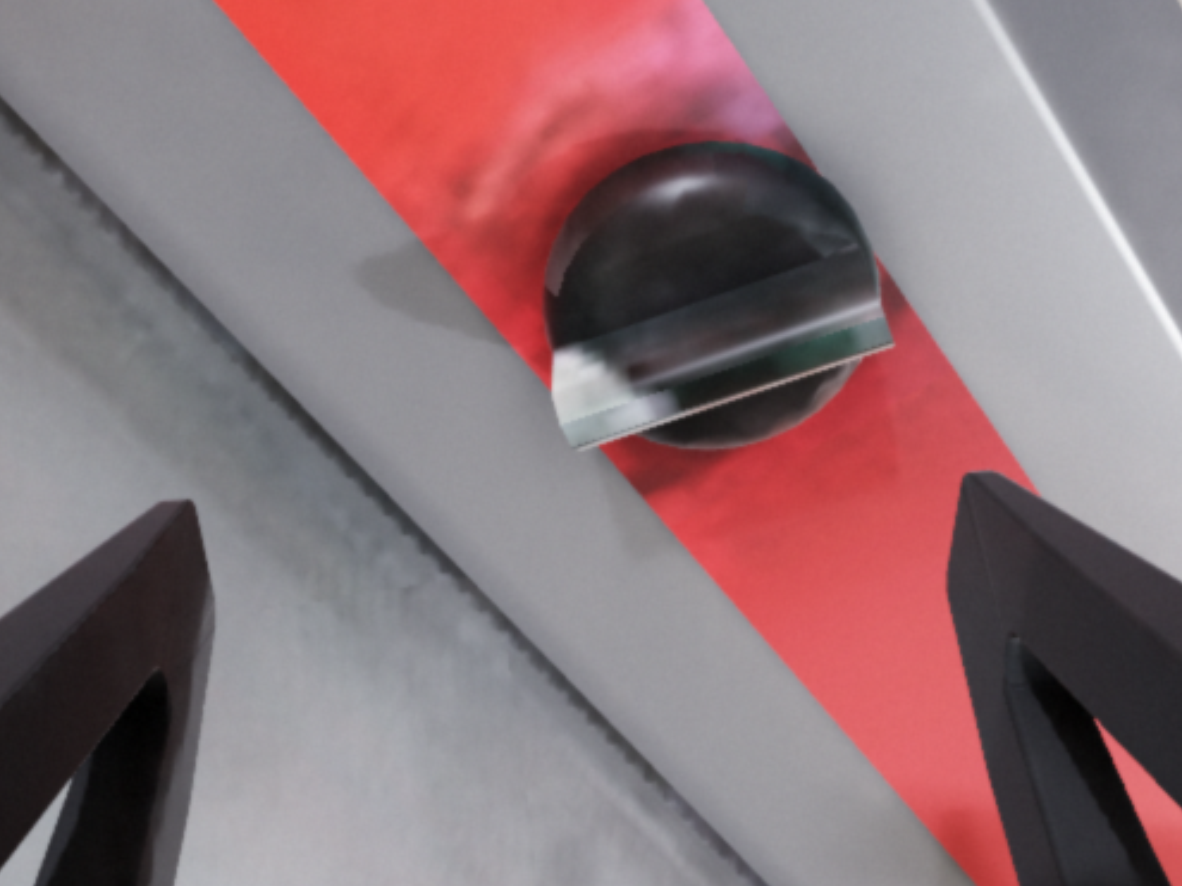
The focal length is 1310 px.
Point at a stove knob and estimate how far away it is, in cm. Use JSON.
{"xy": [698, 342], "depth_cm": 17.5}
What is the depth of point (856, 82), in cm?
17.9
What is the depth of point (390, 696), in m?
0.231
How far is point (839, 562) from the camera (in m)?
0.218
